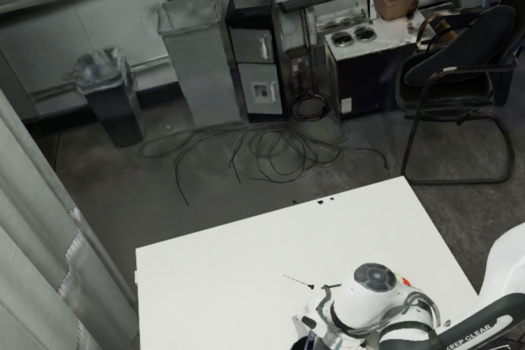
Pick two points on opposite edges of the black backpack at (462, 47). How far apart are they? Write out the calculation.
True size ≈ 55.3 cm
Endpoints: (405, 75), (513, 24)
Apparent size = √((513 - 405)² + (75 - 24)²) = 119 px
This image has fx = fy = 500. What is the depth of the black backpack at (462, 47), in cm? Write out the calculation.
Depth = focal length × true size / apparent size = 500 × 55.3 / 119 = 232.4 cm
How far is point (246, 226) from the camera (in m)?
1.632
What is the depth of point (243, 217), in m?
2.760
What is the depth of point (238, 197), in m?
2.871
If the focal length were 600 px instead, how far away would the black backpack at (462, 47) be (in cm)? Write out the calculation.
Depth = focal length × true size / apparent size = 600 × 55.3 / 119 = 278.8 cm
